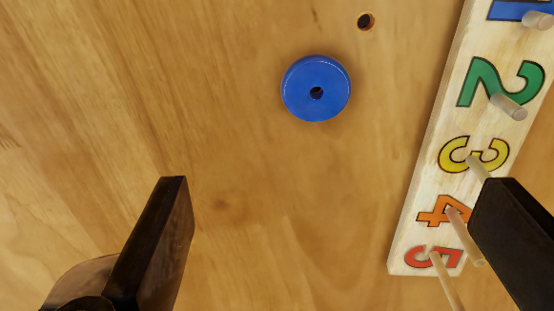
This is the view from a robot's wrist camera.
lateral and vertical gripper move to the blue disk: 0.016 m right, 0.003 m up
TCP correction for the spot at pixel (x=76, y=41): 0.125 m left, 0.021 m up
the wooden peg rack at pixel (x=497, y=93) separation from fingertips: 0.123 m
the blue disk forward offset from the gripper tips along the tool axis: 0.076 m
